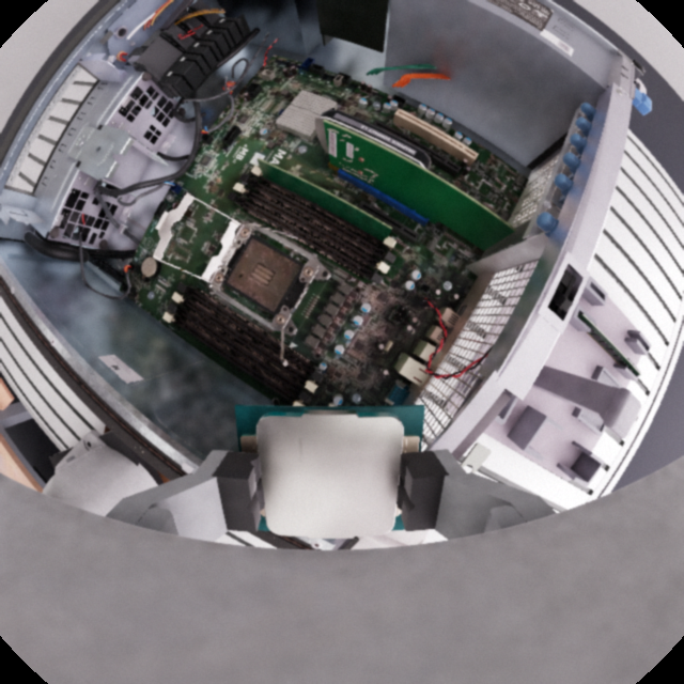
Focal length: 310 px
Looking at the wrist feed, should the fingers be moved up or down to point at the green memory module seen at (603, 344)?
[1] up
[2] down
[1]
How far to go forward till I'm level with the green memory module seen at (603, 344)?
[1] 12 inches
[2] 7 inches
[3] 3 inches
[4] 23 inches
[2]
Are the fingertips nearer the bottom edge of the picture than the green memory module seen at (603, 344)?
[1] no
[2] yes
[2]
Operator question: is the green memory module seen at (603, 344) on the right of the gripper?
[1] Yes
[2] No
[1]
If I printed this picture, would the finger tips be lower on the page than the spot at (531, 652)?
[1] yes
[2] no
[2]
